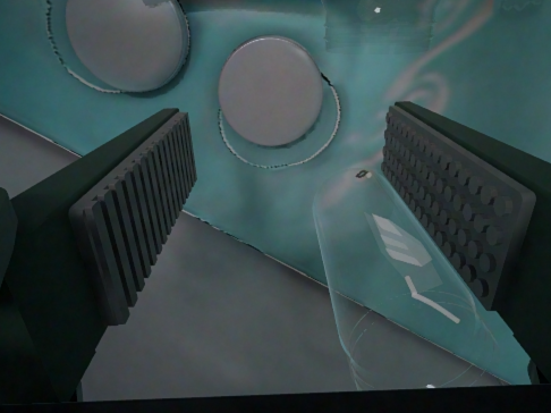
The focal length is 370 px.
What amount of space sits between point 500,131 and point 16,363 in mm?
228

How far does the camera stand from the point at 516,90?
0.626ft

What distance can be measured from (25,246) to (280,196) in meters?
0.177

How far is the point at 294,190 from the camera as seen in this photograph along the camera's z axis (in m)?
0.215

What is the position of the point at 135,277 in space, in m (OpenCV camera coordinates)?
(-0.025, 0.013, 0.067)

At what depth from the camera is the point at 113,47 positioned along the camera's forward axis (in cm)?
17.2

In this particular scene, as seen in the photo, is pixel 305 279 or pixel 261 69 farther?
pixel 305 279

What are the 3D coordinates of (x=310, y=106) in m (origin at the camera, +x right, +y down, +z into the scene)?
(0.017, -0.050, 0.185)

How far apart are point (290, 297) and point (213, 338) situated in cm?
6.9

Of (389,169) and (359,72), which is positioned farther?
(359,72)

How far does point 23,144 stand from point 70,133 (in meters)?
0.023

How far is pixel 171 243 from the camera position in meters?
0.196

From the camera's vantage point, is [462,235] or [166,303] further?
[166,303]

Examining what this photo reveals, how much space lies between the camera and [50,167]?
19.0 centimetres

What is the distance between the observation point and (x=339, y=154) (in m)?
0.206

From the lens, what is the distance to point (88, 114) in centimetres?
19.5

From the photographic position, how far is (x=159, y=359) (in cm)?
13.7
